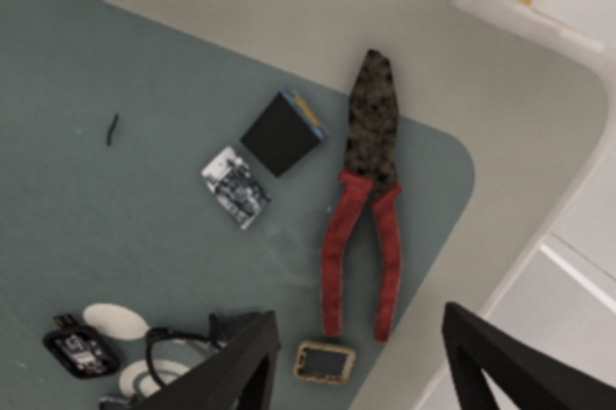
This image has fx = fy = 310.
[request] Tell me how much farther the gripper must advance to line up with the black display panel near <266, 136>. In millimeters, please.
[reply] 82 millimeters.
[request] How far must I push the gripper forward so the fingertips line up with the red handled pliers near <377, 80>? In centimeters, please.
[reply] 7.5 centimeters.
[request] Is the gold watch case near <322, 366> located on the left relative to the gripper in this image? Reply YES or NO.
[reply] YES.
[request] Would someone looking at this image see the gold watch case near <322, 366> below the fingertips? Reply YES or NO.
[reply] YES.
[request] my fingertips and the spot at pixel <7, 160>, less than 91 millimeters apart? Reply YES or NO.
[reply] NO.
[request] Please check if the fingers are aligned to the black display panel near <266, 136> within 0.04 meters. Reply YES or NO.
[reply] NO.
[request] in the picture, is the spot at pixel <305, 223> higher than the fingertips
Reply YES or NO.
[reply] YES.
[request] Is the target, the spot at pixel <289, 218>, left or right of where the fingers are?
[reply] Left.
